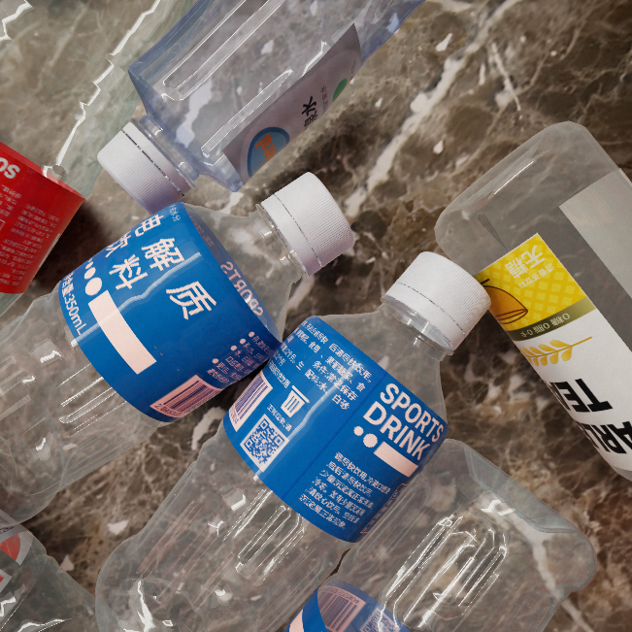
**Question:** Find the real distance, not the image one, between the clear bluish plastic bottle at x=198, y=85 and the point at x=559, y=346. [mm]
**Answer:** 142 millimetres

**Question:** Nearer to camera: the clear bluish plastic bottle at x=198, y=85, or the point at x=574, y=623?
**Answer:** the clear bluish plastic bottle at x=198, y=85

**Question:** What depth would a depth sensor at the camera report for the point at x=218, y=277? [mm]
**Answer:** 134 millimetres

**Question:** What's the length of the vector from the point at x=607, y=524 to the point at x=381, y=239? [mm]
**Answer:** 150 millimetres

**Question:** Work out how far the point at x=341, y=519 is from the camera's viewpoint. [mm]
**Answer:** 132 millimetres

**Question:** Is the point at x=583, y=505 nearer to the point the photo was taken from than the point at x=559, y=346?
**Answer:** no

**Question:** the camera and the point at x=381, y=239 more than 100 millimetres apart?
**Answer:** yes

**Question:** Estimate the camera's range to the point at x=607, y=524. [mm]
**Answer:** 187 millimetres

